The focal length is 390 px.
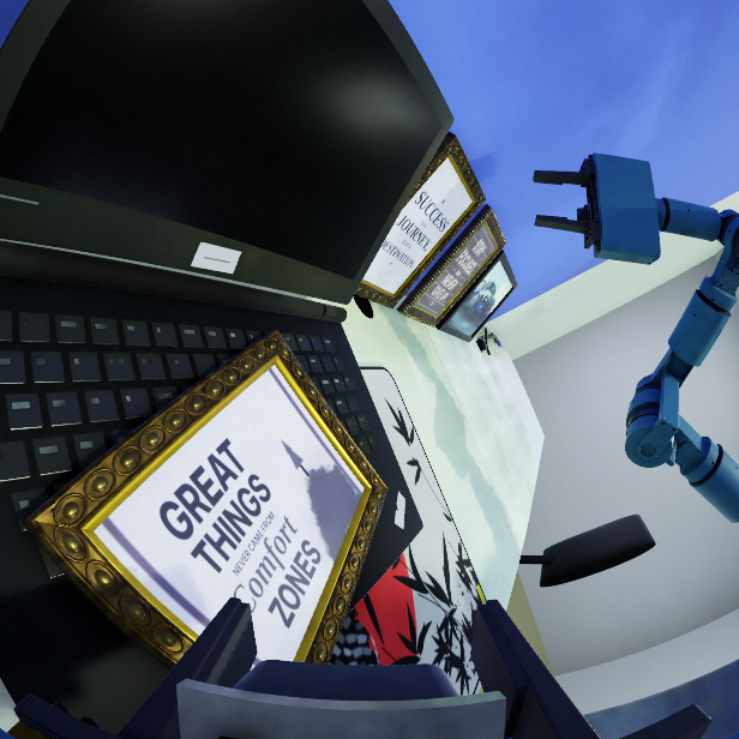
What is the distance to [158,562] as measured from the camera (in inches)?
5.09

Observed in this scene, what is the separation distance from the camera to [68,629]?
0.287ft

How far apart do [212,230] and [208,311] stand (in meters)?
0.053

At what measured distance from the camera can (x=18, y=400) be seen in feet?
0.356

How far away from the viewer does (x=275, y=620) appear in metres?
0.161

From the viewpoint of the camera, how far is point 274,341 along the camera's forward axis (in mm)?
262

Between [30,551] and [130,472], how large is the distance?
2.17 inches

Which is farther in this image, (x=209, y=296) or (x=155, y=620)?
(x=209, y=296)

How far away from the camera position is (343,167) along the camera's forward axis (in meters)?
0.260

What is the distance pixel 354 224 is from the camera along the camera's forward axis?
31.5 cm

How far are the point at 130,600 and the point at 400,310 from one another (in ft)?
1.981

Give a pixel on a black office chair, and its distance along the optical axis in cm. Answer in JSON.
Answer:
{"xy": [566, 560], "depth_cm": 148.5}

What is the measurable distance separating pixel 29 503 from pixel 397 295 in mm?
558

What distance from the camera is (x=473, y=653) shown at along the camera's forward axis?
3.91 inches

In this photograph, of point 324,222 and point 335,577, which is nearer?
point 335,577

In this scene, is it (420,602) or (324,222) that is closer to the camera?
(324,222)

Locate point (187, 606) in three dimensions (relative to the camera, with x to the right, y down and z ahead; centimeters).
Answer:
(-7.7, 10.0, 12.9)

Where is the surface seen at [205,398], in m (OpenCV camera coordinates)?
(-0.085, 0.015, 0.187)
